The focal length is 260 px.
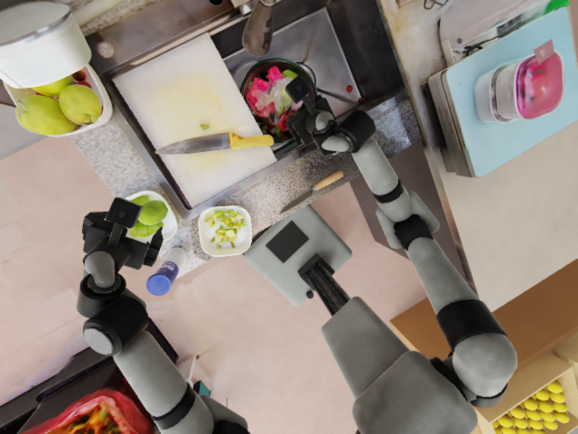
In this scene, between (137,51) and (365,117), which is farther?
(137,51)

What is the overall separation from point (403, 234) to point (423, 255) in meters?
0.060

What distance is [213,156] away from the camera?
0.694 meters

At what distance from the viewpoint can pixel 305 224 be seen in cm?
142.7

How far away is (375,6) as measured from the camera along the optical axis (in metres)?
0.690

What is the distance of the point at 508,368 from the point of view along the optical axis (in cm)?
38.8

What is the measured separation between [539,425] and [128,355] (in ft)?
6.317

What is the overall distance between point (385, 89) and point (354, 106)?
13.9 centimetres

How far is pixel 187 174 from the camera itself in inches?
27.13

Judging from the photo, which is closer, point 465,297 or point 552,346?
point 465,297

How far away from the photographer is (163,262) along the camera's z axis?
603 millimetres

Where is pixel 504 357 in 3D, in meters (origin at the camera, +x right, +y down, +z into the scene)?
(0.323, 0.211, 0.389)

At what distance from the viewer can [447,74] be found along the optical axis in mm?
629

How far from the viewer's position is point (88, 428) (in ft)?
3.569

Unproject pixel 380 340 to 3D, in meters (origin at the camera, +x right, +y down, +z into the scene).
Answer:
(0.227, 0.305, 0.642)

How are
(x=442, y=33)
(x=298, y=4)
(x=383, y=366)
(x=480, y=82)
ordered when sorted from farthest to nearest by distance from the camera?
1. (x=298, y=4)
2. (x=442, y=33)
3. (x=480, y=82)
4. (x=383, y=366)

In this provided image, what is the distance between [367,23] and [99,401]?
5.452 ft
